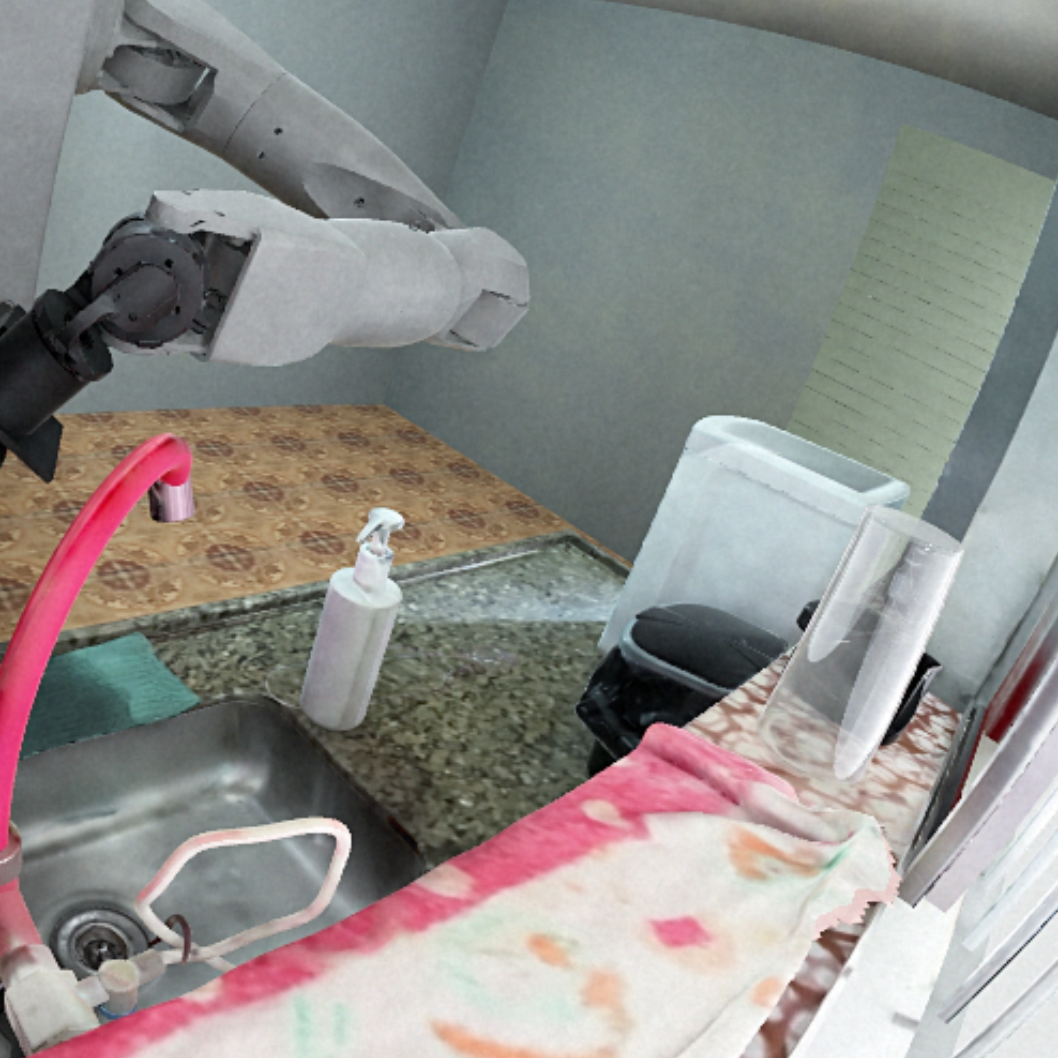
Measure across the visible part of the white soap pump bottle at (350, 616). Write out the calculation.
Actual size ≈ 7.0 cm
Edge pixels: (323, 608), (391, 629)
Apparent size = sqrt((391 - 323)^2 + (629 - 608)^2) = 71 px
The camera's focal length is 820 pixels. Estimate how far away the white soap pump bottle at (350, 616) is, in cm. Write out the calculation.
Depth = focal length * actual size / apparent size = 820 * 7.0 / 71 = 80.8 cm
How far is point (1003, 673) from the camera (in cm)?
62.6
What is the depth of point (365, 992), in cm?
27.5
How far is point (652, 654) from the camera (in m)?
0.80
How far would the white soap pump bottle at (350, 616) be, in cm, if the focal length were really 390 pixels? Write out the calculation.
Depth = focal length * actual size / apparent size = 390 * 7.0 / 71 = 38.5 cm
